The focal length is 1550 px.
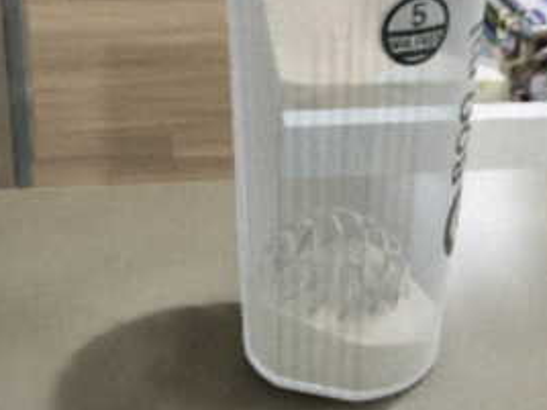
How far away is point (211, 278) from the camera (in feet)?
1.97

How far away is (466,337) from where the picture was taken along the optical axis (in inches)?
22.24

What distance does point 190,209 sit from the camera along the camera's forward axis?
645mm

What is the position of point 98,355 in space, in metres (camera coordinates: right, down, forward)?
(-0.062, 0.053, 0.554)

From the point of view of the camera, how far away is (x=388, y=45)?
45.7 cm

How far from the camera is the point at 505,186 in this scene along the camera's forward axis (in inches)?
26.15

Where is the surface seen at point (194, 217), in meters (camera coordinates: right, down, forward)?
(-0.032, 0.005, 0.640)

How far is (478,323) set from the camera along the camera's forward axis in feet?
1.88

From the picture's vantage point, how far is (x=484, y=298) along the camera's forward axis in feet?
1.93

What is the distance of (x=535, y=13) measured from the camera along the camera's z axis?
108.0 centimetres

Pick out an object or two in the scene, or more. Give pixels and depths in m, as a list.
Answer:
- clear shaker bottle (315, 98): 0.471 m
